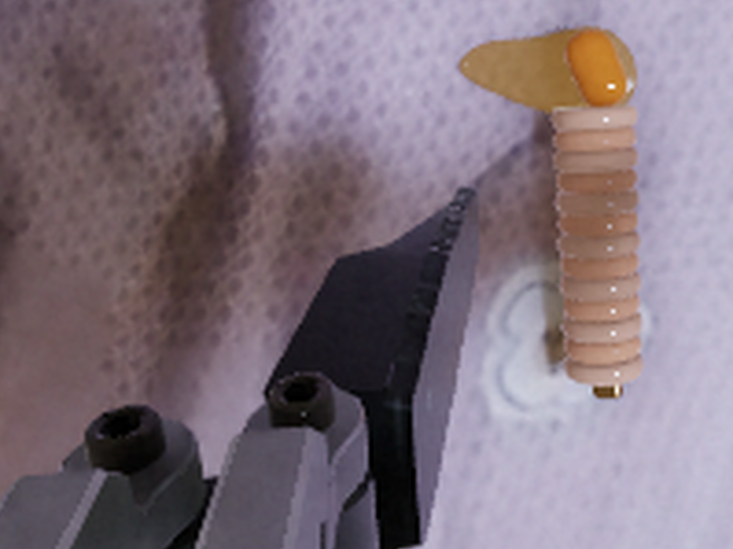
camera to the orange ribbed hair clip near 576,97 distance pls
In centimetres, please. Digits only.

17.2

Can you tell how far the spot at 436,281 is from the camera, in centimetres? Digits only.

9.9

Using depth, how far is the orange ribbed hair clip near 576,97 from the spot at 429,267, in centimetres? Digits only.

8.9

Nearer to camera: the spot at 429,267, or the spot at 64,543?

spot at 64,543

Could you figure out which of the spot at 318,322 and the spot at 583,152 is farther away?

spot at 583,152

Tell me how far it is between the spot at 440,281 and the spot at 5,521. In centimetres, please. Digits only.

4.9

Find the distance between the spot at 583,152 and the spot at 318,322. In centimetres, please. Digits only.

9.3

